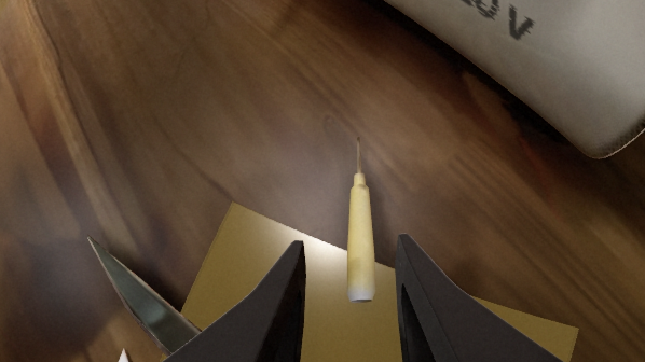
> Distance, please: fingertips to point (93,212). I need it in centimetres. Use a full sentence.
Point (93,212) is located 11.9 cm from the end effector's fingertips.
